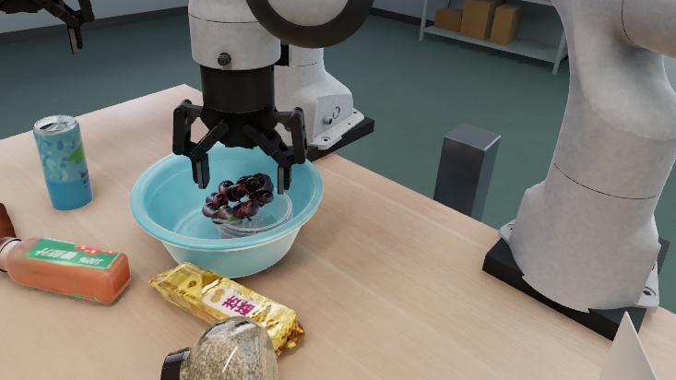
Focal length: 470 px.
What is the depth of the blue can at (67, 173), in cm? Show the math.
Physical size: about 12.8 cm
Opposite edges: (53, 116), (76, 209)
Size in the image = sqrt((76 - 53)^2 + (209 - 116)^2) = 96 px
Distance from the camera = focal length * physical size / size in the image = 470 * 12.8 / 96 = 62.7 cm
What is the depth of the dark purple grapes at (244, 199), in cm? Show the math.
Physical size: about 7.8 cm
Opposite edges: (202, 210), (271, 193)
Size in the image = sqrt((271 - 202)^2 + (210 - 193)^2) = 71 px
Distance from the camera = focal length * physical size / size in the image = 470 * 7.8 / 71 = 51.6 cm
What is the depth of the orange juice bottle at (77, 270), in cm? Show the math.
Physical size: about 14.0 cm
Opposite edges: (0, 254), (129, 281)
Size in the image = sqrt((129 - 0)^2 + (281 - 254)^2) = 132 px
Distance from the camera = focal length * physical size / size in the image = 470 * 14.0 / 132 = 49.8 cm
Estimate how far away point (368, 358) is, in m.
0.469
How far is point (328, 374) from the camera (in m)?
0.450
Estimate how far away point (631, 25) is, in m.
0.422
